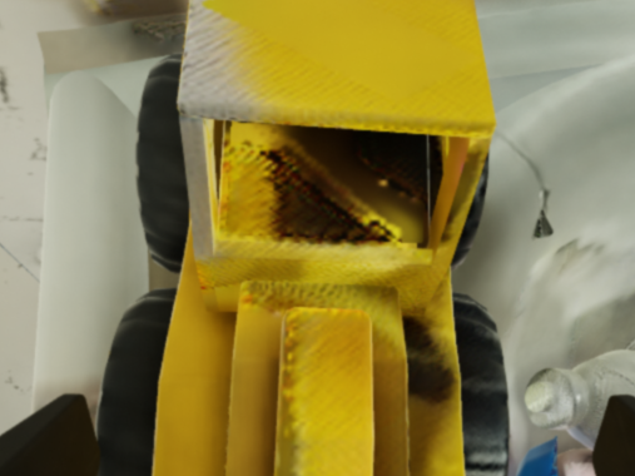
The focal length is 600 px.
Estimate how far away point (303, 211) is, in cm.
9.6
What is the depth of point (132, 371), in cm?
11.4
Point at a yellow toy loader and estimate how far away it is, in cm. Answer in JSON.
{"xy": [342, 117], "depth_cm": 7.5}
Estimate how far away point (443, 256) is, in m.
0.093
